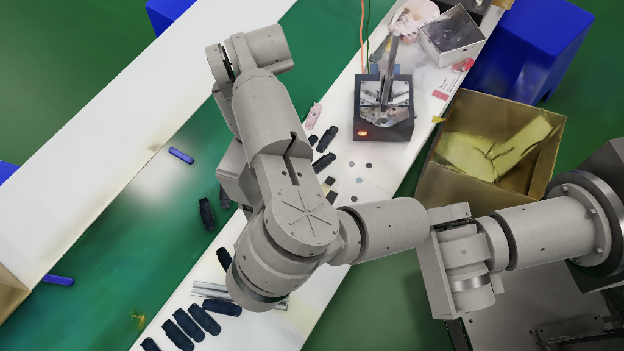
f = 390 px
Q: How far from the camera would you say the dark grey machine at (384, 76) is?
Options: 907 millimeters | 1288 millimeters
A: 907 millimeters
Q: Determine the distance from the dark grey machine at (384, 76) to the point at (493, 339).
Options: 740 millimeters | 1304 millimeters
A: 740 millimeters
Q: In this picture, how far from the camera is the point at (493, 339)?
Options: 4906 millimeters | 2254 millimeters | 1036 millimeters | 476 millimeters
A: 1036 millimeters
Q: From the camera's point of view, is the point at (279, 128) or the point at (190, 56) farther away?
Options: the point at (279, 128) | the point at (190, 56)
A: the point at (190, 56)
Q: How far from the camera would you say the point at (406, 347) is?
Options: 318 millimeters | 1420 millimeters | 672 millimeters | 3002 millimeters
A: 1420 millimeters
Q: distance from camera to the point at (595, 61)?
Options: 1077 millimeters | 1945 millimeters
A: 1945 millimeters
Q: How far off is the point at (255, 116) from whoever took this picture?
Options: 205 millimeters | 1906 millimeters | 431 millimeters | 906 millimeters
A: 431 millimeters
